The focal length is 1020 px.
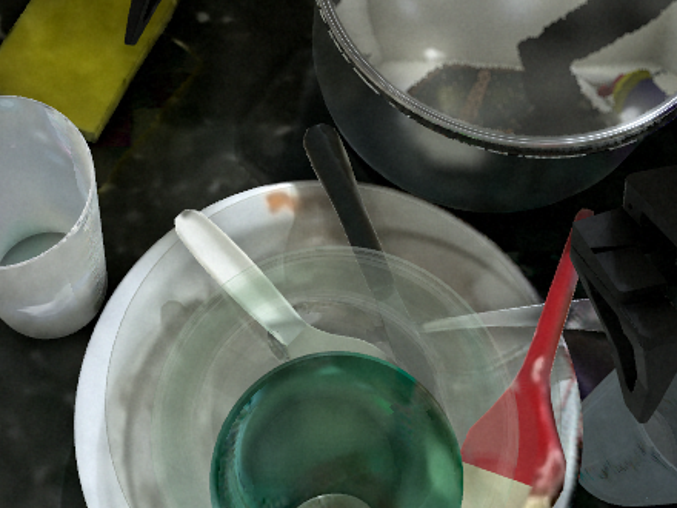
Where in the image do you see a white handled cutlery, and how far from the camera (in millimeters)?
(213,253), 533 millimeters

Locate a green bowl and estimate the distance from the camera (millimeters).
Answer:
(362,436), 523 millimeters

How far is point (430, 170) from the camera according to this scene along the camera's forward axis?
57.7 cm

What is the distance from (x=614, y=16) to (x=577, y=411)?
0.670ft

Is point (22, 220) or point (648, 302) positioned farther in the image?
point (22, 220)

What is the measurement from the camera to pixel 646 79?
531mm

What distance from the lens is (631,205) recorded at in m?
0.413

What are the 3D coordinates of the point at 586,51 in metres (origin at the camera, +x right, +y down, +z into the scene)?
(0.124, -0.101, 0.521)

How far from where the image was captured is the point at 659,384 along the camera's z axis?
410 millimetres

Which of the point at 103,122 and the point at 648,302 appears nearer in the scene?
the point at 648,302

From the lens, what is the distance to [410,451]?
516 millimetres

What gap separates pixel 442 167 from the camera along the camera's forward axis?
1.864 feet

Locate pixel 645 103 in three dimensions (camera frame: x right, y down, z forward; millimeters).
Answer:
(157, -77, 533)

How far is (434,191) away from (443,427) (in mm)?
163

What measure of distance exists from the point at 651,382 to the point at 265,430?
19.7cm

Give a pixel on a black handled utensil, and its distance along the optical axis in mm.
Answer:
(325, 165), 548 mm

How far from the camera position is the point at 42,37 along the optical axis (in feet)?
2.057

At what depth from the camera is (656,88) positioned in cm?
53.4

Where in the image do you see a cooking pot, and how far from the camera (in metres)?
(388,150), 0.583 metres

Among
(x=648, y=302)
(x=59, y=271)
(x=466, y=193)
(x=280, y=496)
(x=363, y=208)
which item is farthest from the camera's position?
(x=466, y=193)

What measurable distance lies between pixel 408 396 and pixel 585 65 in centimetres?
18.8
